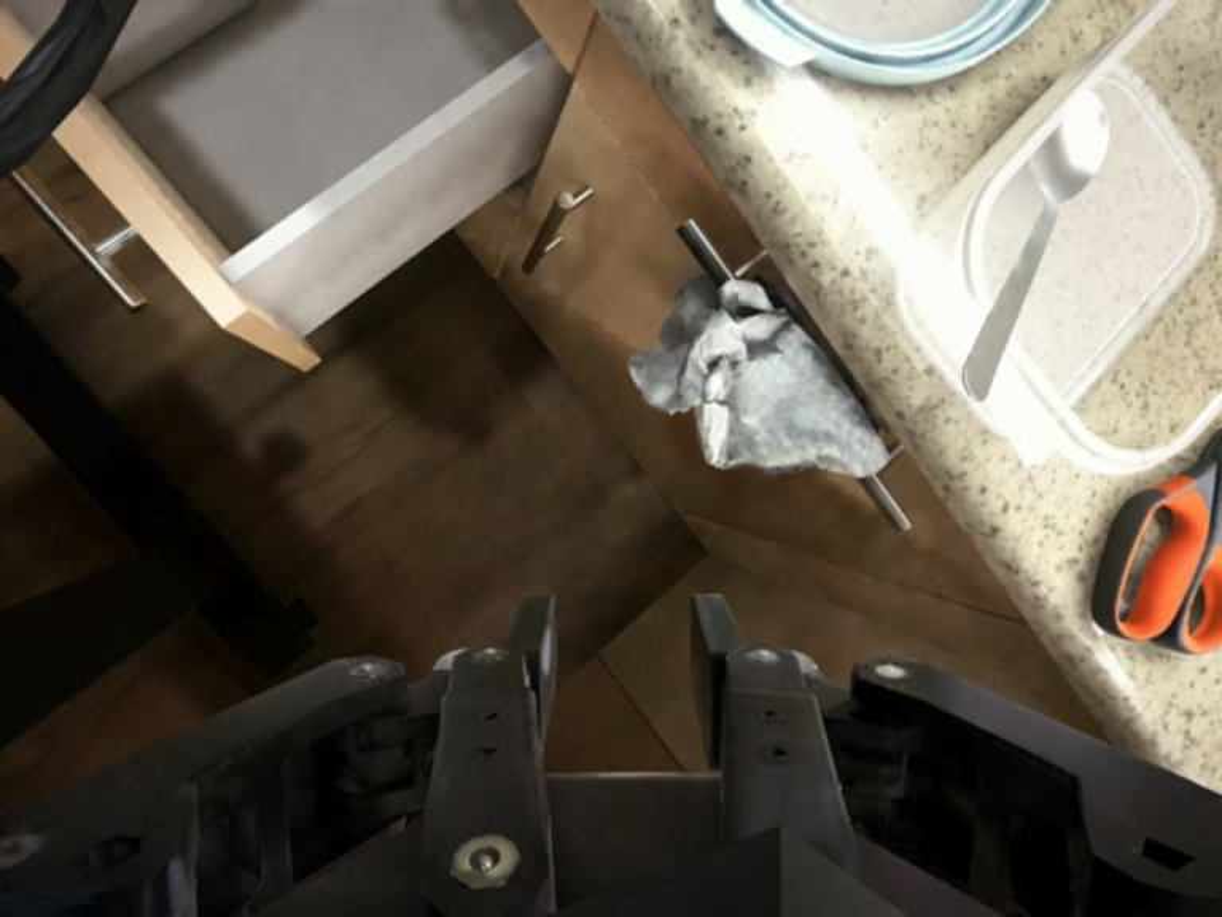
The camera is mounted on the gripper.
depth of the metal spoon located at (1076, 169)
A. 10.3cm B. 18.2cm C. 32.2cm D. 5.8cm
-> C. 32.2cm
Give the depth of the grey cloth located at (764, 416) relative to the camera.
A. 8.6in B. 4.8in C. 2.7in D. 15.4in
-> D. 15.4in
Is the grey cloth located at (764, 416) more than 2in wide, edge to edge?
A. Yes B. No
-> A. Yes
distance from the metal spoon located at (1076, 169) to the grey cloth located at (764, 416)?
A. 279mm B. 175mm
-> B. 175mm
